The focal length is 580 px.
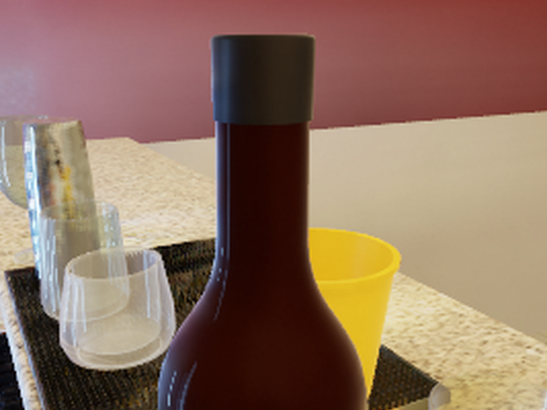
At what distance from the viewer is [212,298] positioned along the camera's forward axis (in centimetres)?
18.8

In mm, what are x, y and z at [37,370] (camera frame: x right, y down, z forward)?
(-209, 146, 499)

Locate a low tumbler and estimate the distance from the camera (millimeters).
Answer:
(93, 316), 465 millimeters

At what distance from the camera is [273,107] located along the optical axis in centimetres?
16.7

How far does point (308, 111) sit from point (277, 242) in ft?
0.131

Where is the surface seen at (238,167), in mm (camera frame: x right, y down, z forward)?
(-10, -11, 173)

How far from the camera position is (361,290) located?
0.389 m

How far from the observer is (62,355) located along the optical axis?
0.510m

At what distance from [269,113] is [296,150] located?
0.014 metres

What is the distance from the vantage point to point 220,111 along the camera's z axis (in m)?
0.173

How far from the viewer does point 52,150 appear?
2.073ft

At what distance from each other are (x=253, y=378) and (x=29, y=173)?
0.545m

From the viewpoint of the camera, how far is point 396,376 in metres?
0.499

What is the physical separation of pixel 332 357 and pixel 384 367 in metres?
0.342

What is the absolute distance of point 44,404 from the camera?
437 mm
